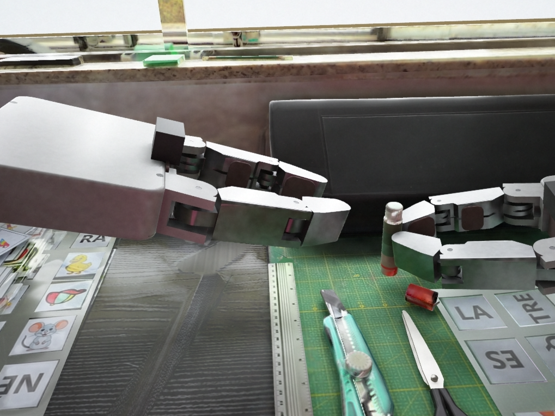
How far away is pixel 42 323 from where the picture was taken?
423mm

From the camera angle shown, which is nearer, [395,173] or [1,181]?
[1,181]

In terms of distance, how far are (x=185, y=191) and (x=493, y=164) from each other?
423mm

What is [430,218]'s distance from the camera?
43.5cm

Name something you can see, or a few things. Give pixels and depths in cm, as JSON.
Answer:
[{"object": "black handled scissors", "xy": [445, 407], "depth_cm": 32.1}, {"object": "glue stick", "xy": [390, 225], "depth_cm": 41.9}, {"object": "silver ruler", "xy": [283, 351], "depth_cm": 37.8}, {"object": "green pencil", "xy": [231, 57], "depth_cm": 61.6}, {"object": "green rectangular block", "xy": [154, 59], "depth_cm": 59.6}, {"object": "teal utility knife", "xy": [356, 401], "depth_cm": 31.9}]

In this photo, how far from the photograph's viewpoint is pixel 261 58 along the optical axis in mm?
611

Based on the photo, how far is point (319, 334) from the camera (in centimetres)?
39.9

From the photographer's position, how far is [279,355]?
373 millimetres

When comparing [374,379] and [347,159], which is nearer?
[374,379]

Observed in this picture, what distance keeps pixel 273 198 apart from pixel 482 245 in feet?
0.657

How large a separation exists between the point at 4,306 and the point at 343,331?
37.2 centimetres

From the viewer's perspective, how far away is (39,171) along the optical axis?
24.3cm

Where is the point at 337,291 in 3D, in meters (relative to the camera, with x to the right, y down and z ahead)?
(0.068, 0.094, 0.455)

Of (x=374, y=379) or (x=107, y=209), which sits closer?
(x=107, y=209)

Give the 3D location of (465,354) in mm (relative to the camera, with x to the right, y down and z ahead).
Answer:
(174, 135, 373)

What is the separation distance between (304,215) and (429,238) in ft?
0.502

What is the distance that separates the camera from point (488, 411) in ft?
1.055

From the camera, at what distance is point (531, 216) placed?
1.422ft
